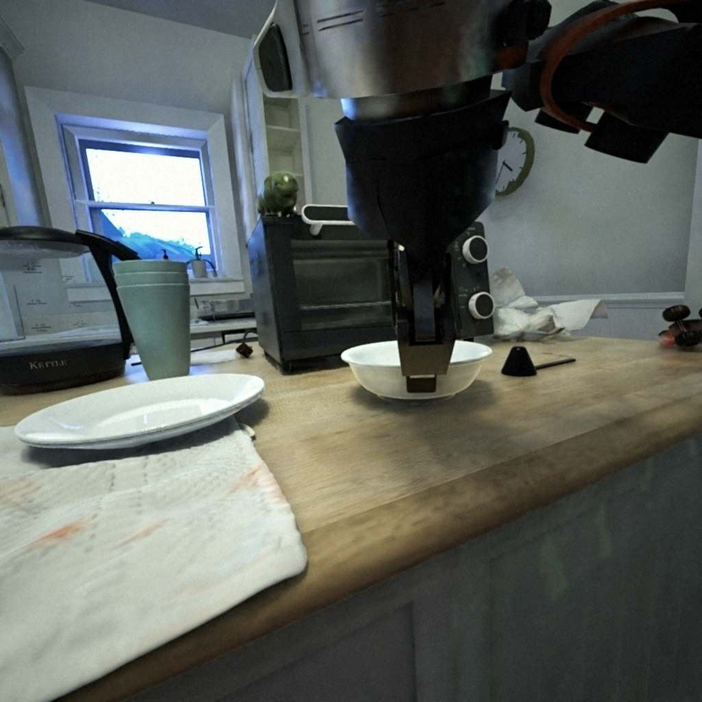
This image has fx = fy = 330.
Question: Let me know the depth of the stacked white plates at [158, 435]. (in centimeters)
Answer: 21.0

Question: quick q: the green reptile toy at [277, 186] under 79 cm from the cam? Answer yes or no.
Answer: Yes.

Question: How far is the black scoop at [524, 367] from me, looking through this camera? (in centimeters)
Answer: 35.4

Question: Estimate the camera's range to the white plate at [103, 406]. (in centimeters)
Answer: 30.0

